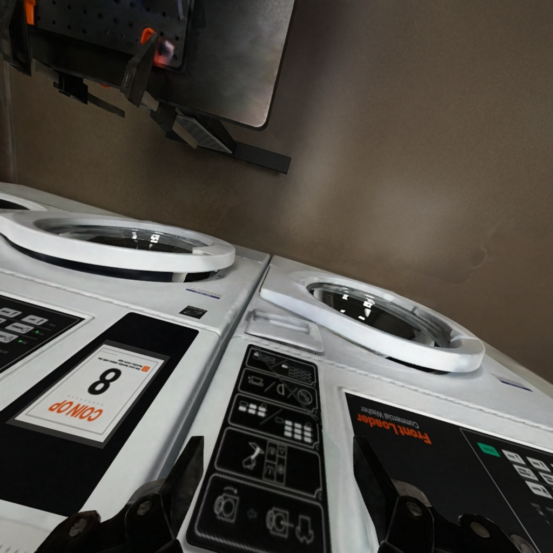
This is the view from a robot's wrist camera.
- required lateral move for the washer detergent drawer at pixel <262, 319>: left
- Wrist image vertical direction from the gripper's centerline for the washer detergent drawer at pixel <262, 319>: up
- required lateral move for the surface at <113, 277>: left
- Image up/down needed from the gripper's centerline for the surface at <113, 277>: up
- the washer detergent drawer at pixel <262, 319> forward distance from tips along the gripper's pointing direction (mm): 277
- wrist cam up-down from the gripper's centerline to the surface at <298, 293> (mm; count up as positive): 83
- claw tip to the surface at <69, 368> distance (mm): 236
